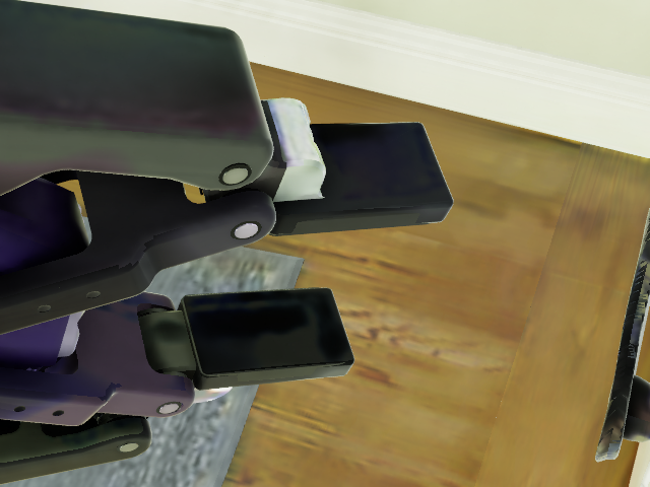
[INFO] nearest pick (the point at (x=417, y=152), the point at (x=204, y=42)): the point at (x=204, y=42)
[INFO] the point at (x=168, y=96) observed depth: 0.214 m
[INFO] Euclidean distance the point at (x=168, y=96) to the point at (x=188, y=168): 0.013 m
[INFO] nearer the camera, the point at (x=140, y=158) or the point at (x=387, y=14): the point at (x=140, y=158)
[INFO] Euclidean the point at (x=387, y=14)–the point at (x=95, y=28): 1.403 m
